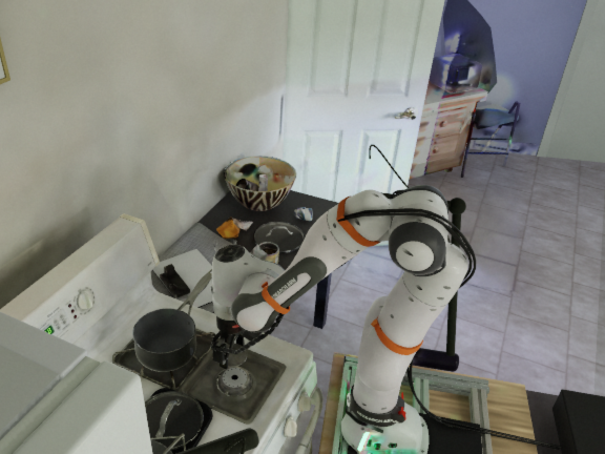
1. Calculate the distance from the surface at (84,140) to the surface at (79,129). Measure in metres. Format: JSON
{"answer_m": 0.04}
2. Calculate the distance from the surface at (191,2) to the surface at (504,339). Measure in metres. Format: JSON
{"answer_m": 2.22}
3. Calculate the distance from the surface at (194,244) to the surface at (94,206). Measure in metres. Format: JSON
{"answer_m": 0.58}
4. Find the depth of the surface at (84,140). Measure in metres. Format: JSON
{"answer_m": 1.67}
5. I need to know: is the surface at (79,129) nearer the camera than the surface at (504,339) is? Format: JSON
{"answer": true}
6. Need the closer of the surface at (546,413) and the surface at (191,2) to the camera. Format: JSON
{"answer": "surface at (546,413)"}
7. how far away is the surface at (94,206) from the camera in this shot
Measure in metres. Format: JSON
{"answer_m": 1.79}
